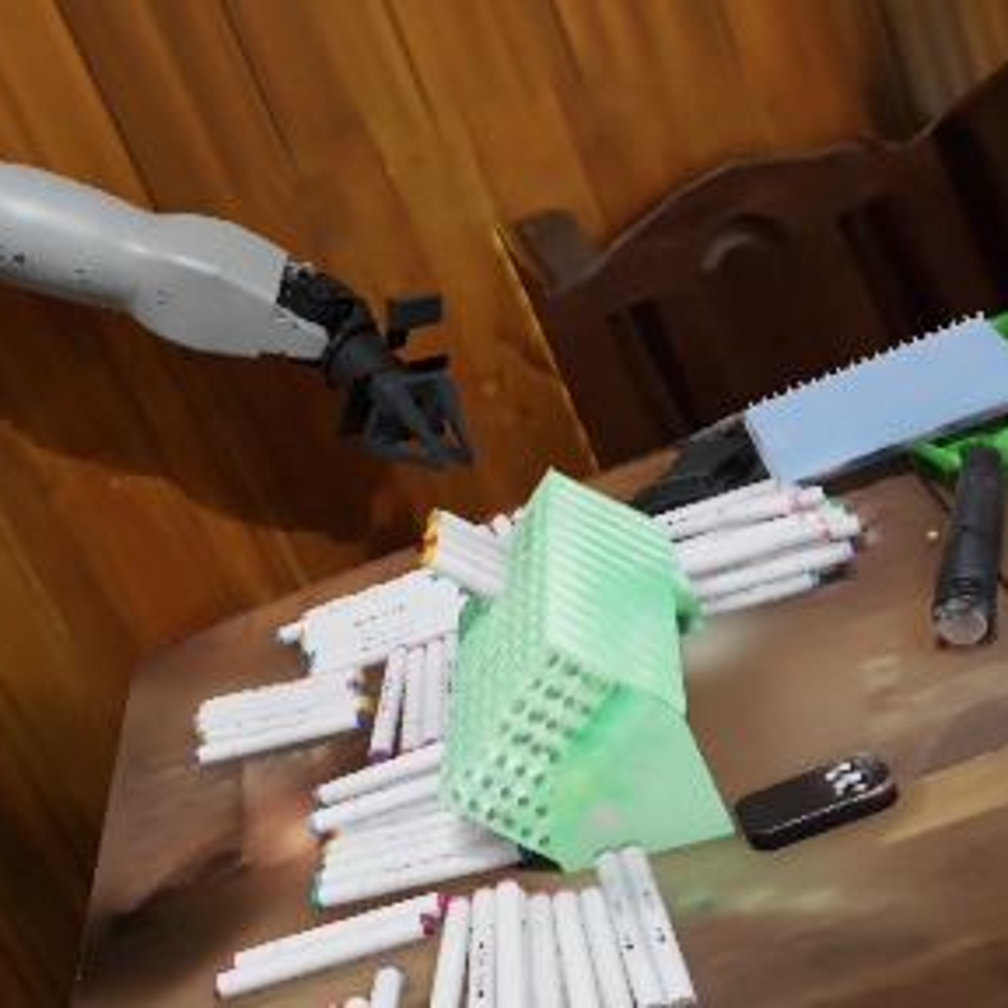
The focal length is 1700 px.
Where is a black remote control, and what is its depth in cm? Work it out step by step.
Location: (813, 796)
Edge pixels: (742, 829), (892, 774)
Apparent size = sqrt((892 - 742)**2 + (829 - 774)**2) = 160 px
True size ~ 9.2 cm
Distance = focal length * true size / apparent size = 1700 * 9.2 / 160 = 97.7 cm
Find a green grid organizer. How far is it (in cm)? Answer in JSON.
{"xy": [544, 726], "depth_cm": 101.6}
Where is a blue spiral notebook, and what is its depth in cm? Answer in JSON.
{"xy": [831, 428], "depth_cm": 135.6}
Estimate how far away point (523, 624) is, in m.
1.053
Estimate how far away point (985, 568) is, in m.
1.103
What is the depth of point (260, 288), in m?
1.486
